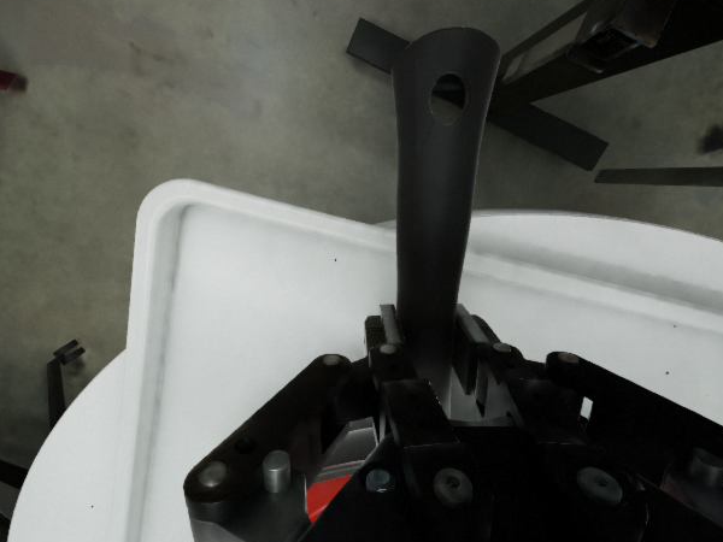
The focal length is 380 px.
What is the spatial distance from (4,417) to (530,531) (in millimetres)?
1588

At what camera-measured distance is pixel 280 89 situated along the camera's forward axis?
875 mm

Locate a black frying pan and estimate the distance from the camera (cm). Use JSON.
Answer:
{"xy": [431, 286], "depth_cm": 13.3}

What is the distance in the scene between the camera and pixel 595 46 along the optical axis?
0.707 ft

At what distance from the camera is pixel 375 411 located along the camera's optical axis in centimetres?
12.1

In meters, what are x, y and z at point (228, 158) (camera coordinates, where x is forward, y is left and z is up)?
(0.914, 0.332, 0.278)

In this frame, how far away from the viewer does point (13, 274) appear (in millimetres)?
983

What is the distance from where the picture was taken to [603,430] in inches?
4.22

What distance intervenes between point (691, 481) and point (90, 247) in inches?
46.89

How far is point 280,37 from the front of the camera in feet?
2.772

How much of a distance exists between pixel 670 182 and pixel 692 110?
0.753 meters

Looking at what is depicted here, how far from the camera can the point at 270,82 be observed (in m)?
0.870

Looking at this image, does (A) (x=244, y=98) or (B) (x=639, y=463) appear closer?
(B) (x=639, y=463)

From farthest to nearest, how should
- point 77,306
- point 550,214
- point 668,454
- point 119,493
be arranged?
point 77,306 > point 119,493 > point 550,214 > point 668,454

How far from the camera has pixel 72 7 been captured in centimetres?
81.6

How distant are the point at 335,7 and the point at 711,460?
983mm

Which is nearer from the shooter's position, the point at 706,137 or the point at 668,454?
the point at 668,454

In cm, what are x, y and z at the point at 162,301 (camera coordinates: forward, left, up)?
(24.4, 13.3, -2.0)
